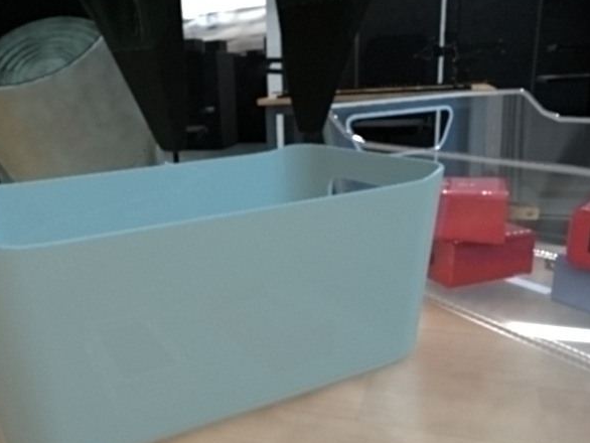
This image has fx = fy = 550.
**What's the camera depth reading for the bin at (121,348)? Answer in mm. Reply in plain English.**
The depth at the bin at (121,348) is 174 millimeters.

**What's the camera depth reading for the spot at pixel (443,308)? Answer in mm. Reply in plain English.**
The depth at the spot at pixel (443,308) is 314 millimeters.

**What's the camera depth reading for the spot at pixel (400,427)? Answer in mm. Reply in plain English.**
The depth at the spot at pixel (400,427) is 209 millimeters.

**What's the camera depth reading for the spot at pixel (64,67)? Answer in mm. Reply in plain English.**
The depth at the spot at pixel (64,67) is 262 millimeters.

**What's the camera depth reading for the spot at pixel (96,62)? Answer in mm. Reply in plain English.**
The depth at the spot at pixel (96,62) is 276 millimeters.

